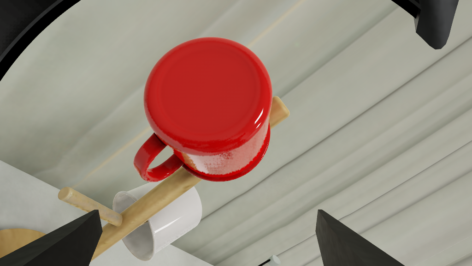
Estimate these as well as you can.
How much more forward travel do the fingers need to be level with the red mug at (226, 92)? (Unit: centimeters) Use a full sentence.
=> The fingertips would draw even with the red mug at (226, 92) after a forward move of 4.9 centimeters.
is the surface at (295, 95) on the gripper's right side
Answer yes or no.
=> yes
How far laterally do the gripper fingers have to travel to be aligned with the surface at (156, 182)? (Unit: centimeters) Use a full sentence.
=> With respect to the gripper tips, the lateral displacement of the surface at (156, 182) is 7.3 centimeters to the left.
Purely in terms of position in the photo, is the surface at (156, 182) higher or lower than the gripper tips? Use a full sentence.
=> The surface at (156, 182) is higher in the photo.
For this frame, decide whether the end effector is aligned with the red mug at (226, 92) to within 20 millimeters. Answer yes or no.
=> no
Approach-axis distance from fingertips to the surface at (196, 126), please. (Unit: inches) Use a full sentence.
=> Ignoring sideways offset, the surface at (196, 126) is ahead of the fingertips along the approach axis by 1.5 inches.
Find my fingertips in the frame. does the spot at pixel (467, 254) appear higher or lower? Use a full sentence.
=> In the frame, the spot at pixel (467, 254) appears lower than the fingertips.
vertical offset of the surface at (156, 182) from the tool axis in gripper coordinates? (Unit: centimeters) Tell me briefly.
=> You'd move 7.9 centimeters down.
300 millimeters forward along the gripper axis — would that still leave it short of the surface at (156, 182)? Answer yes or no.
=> no
